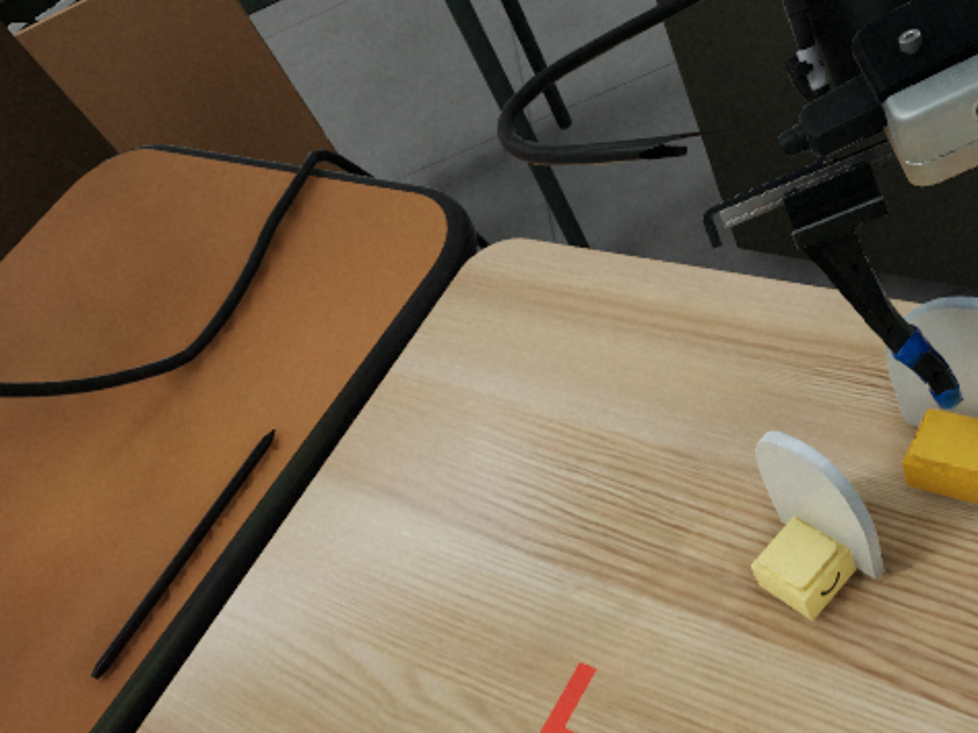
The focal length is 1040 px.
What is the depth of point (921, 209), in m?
1.347
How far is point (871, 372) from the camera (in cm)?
52.7
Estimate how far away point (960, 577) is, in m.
0.453
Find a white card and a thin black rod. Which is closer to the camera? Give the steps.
White card: at (818, 537), depth ≈ 45.9 cm
Thin black rod: at (256, 457), depth ≈ 62.7 cm
Comparison: 45.9 < 62.7
Closer: white card
